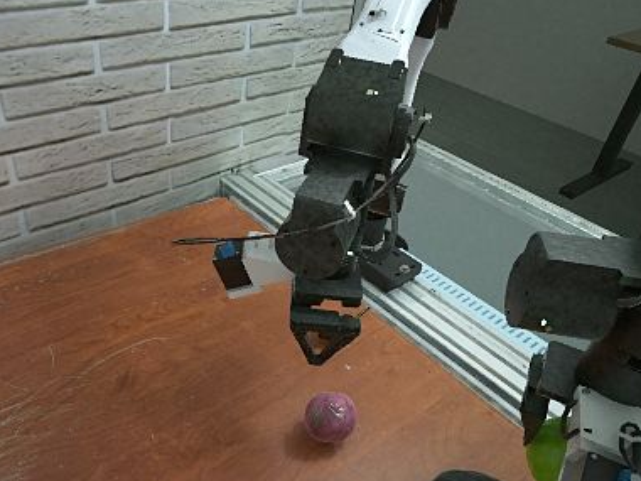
Measured across, the pink round produce comes to 0.056 meters.
The pink round produce appears at a camera distance of 0.578 meters.
